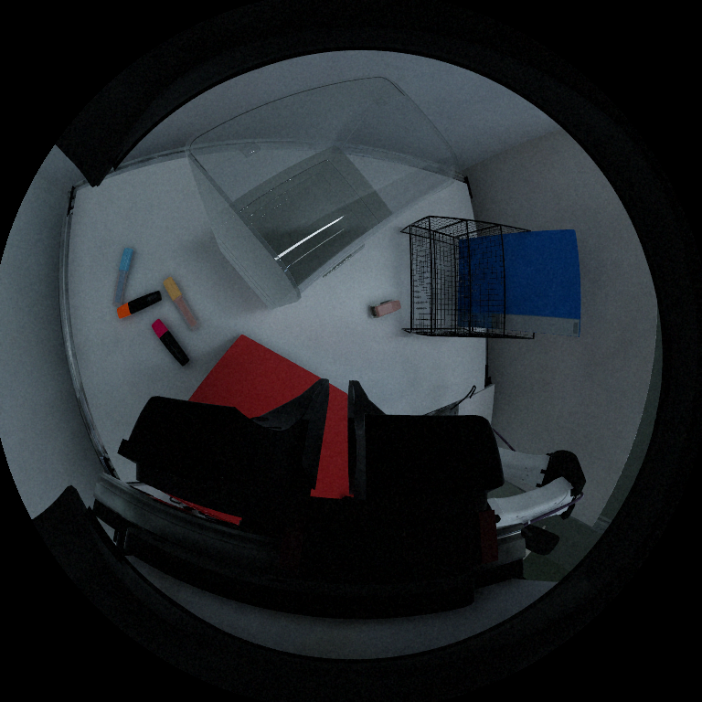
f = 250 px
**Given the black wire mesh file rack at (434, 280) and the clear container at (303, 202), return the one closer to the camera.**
clear container

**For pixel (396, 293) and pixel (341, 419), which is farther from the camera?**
pixel (396, 293)

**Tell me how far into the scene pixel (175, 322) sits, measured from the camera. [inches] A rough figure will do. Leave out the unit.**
15

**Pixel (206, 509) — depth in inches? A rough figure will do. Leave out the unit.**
6

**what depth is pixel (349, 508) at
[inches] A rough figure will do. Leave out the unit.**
1

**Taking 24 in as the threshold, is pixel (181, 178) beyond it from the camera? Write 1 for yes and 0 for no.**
0

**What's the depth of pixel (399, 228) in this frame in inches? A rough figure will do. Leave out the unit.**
22

